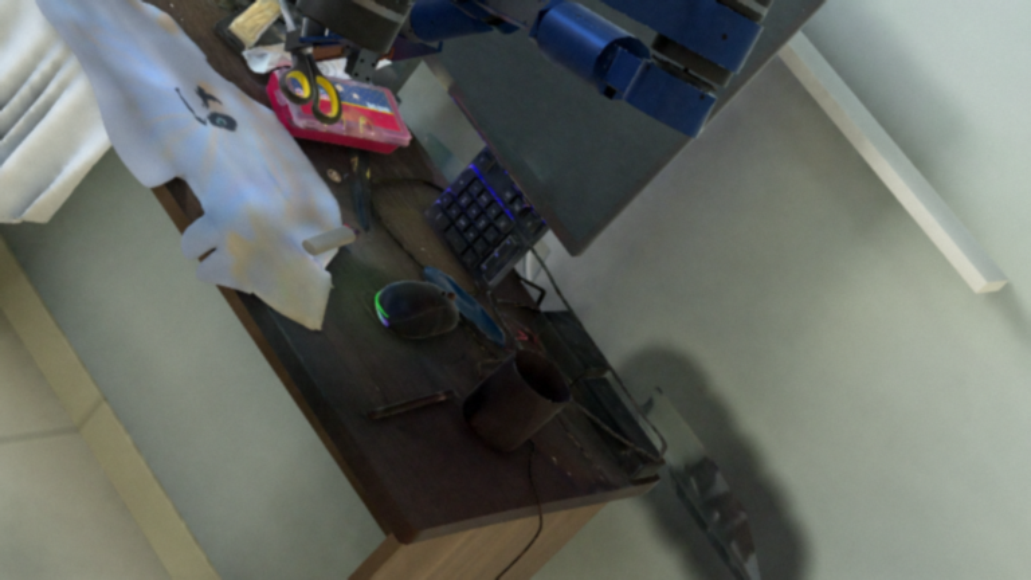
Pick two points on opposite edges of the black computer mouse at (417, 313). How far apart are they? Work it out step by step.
Physical size ≈ 6.2 cm
Opposite edges: (417, 281), (417, 337)
Size in pixels = 337 - 281 = 56 px
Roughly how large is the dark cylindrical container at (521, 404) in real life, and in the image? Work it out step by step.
Physical size ≈ 11.3 cm
Opposite edges: (477, 436), (554, 365)
Size in pixels = sqrt((554 - 477)^2 + (436 - 365)^2) = 105 px
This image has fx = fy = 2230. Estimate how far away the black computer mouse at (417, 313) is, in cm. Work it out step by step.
Distance from the camera = focal length * physical size / size in pixels = 2230 * 6.2 / 56 = 246.9 cm
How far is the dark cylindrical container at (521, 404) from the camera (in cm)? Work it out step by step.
Distance from the camera = focal length * physical size / size in pixels = 2230 * 11.3 / 105 = 240.0 cm
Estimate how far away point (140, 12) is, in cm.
252.5
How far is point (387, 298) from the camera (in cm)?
241.7
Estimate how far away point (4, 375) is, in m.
3.18
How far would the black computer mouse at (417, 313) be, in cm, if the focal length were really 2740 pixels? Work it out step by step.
Distance from the camera = focal length * physical size / size in pixels = 2740 * 6.2 / 56 = 303.4 cm
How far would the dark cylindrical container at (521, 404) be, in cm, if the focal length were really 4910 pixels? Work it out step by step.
Distance from the camera = focal length * physical size / size in pixels = 4910 * 11.3 / 105 = 528.4 cm
